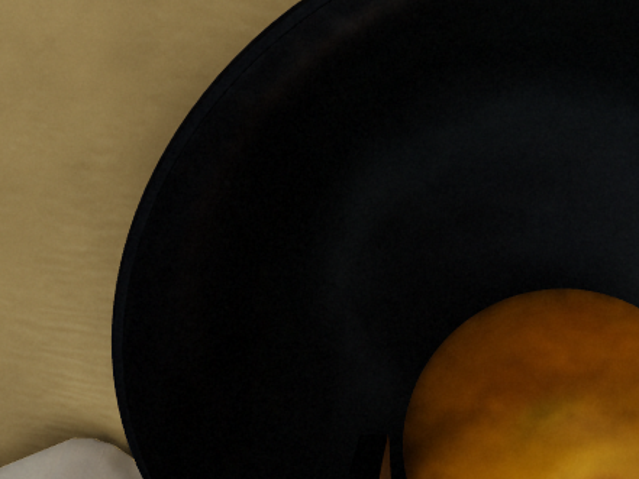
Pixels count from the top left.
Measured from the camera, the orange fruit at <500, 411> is 12.2 centimeters away.
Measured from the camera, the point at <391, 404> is 18.0 centimeters away.
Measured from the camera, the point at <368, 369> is 17.7 centimeters away.
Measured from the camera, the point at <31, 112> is 15.9 centimeters away.
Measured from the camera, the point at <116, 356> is 10.5 centimeters away.
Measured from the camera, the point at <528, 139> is 15.2 centimeters away.
